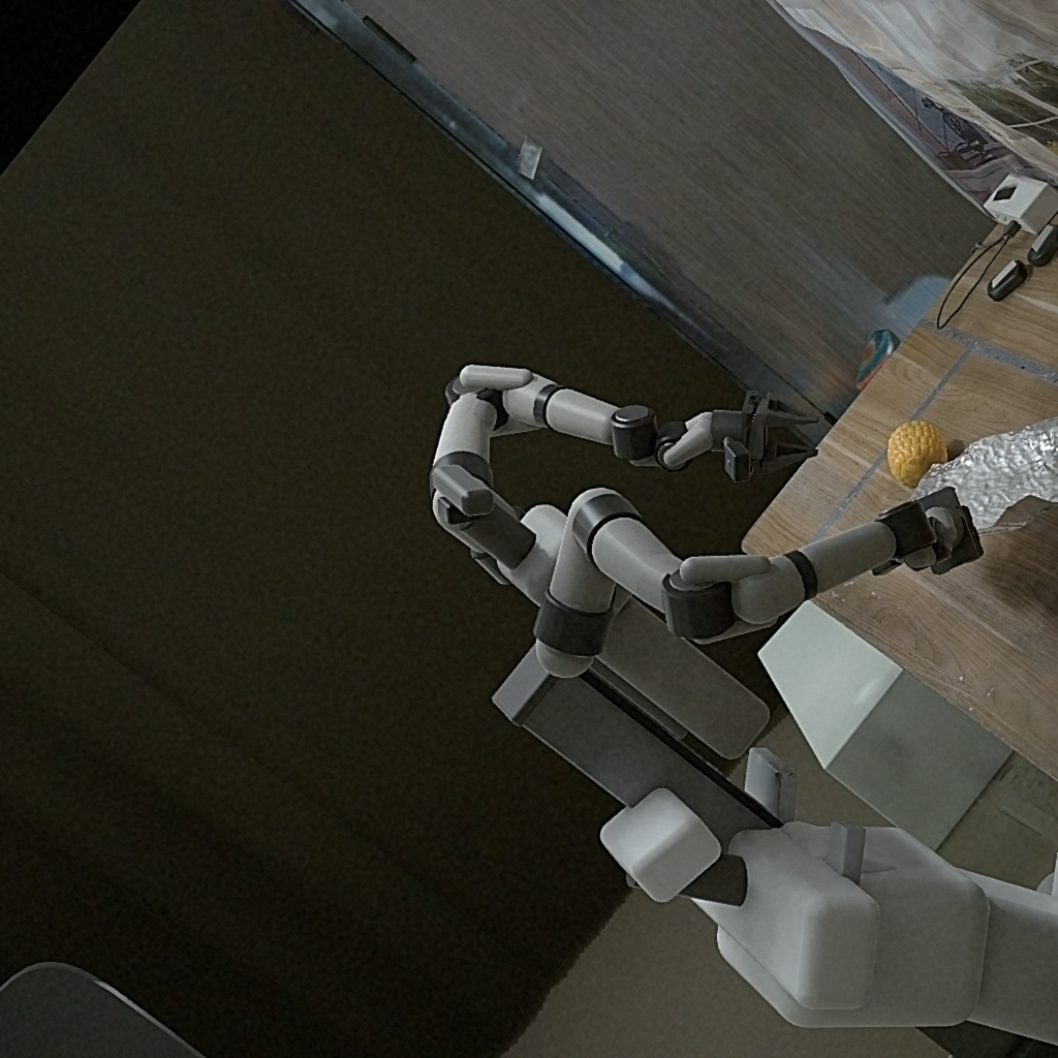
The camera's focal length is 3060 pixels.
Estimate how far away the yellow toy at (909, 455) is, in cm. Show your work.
Actual size: about 9.7 cm
Endpoints: (891, 471), (939, 430)
Size in the image = sqrt((939 - 891)^2 + (471 - 430)^2) = 63 px
Depth = focal length * actual size / size in the image = 3060 * 9.7 / 63 = 471.1 cm
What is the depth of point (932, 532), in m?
3.814
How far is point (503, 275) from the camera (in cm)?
590.2
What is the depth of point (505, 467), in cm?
598.4
